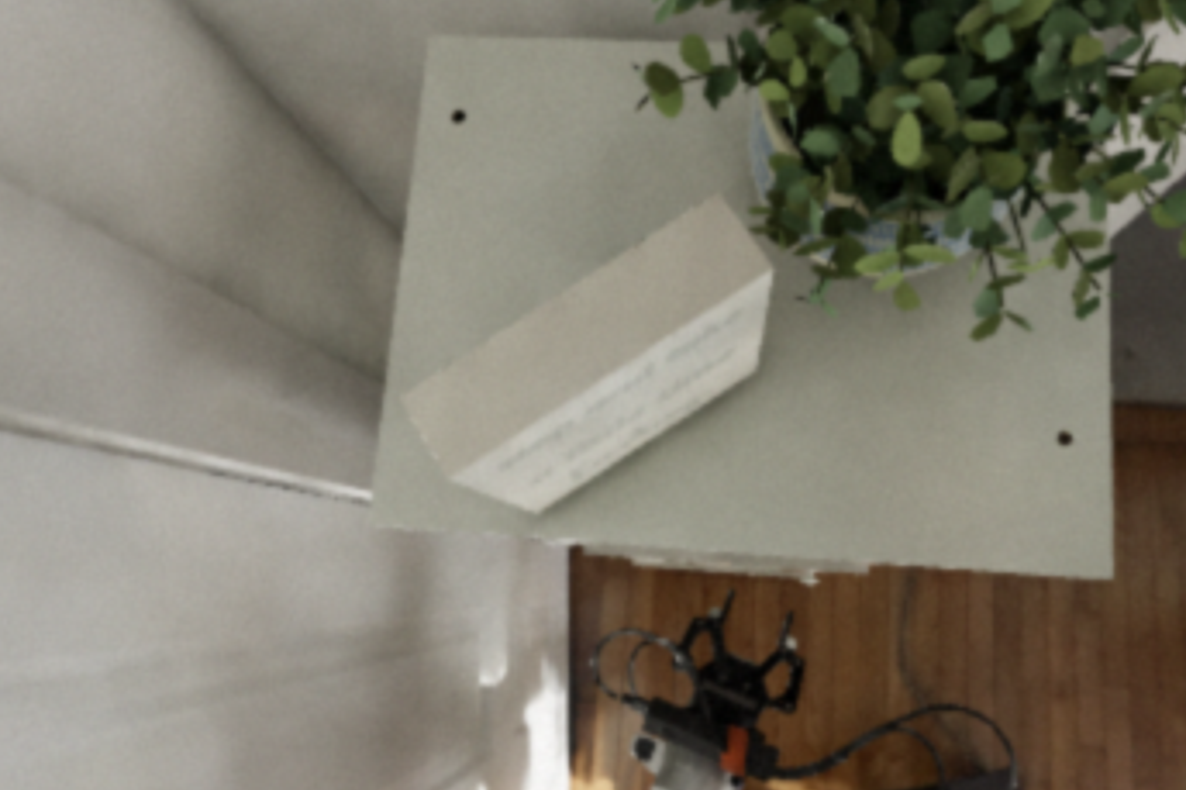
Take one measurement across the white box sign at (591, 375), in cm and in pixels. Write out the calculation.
Actual size ≈ 14.6 cm
Opposite edges: (445, 470), (768, 261)
Size in pixels = √((768 - 445)² + (470 - 261)²) = 385 px
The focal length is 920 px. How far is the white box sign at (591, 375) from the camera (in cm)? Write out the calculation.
Depth = focal length × actual size / size in pixels = 920 × 14.6 / 385 = 34.9 cm
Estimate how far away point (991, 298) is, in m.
0.374
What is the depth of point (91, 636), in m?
0.515
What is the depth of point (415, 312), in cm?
54.1
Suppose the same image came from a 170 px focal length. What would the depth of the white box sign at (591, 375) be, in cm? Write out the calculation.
Depth = focal length × actual size / size in pixels = 170 × 14.6 / 385 = 6.4 cm
